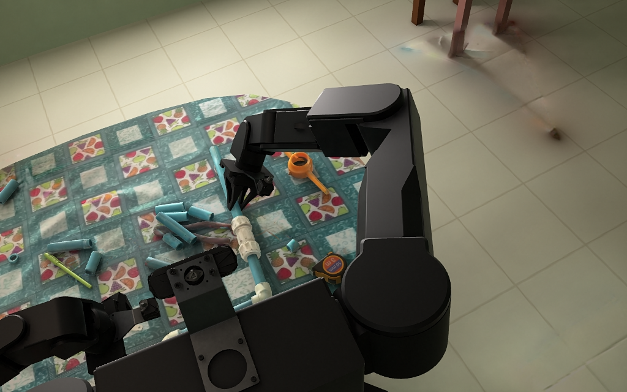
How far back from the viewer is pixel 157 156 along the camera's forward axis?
129.5cm

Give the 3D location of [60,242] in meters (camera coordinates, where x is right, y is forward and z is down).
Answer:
(-0.548, 1.137, 0.102)

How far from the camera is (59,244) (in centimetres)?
113.5

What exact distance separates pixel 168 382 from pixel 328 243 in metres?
0.622

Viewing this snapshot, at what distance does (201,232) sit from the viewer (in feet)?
3.787

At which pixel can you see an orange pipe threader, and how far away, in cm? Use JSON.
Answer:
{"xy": [296, 157], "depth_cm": 123.2}

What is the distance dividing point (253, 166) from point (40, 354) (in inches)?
20.25

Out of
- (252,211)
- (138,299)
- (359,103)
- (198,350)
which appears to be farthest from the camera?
(252,211)

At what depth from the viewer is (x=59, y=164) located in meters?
1.301

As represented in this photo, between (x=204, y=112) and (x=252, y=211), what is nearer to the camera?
(x=252, y=211)

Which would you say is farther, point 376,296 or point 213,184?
point 213,184

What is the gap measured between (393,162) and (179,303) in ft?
1.182

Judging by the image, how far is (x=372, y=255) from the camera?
24.05 inches

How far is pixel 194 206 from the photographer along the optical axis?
117.5cm

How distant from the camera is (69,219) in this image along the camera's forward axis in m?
1.199

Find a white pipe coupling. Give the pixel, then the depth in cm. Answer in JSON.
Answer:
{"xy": [247, 249], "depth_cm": 104.7}

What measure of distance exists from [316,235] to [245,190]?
0.607ft

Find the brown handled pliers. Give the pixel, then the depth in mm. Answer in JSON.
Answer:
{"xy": [196, 226], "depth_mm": 1153}

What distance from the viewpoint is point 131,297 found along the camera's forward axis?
1071 millimetres

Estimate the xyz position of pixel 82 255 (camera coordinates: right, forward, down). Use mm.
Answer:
(-501, 1140, 128)

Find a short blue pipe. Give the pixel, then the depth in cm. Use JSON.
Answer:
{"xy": [74, 246], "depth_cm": 113.3}
